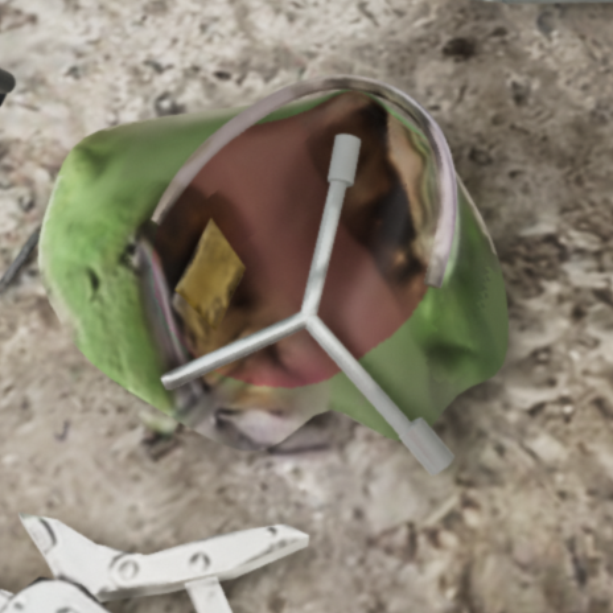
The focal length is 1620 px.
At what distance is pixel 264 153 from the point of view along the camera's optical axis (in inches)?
26.61

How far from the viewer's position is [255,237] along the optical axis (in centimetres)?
68.2

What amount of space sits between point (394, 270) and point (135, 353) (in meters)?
0.111

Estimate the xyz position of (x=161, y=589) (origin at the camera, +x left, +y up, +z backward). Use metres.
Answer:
(0.057, -0.111, -0.642)

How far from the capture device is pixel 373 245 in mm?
677

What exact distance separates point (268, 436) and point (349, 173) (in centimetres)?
11.4

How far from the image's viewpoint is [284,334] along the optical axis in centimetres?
66.4

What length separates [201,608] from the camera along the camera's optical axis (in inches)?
25.06

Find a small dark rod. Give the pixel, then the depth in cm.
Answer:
[33,241], 71.4 cm

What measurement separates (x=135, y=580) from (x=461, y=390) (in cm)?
15.9

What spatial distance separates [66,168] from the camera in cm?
71.0

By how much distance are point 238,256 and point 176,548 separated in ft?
0.409

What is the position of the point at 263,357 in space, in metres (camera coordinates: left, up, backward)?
(0.018, -0.021, -0.676)

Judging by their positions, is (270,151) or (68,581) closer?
(68,581)

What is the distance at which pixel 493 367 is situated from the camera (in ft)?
2.275

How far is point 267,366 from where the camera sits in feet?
2.215

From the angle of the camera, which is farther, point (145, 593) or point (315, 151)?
point (315, 151)
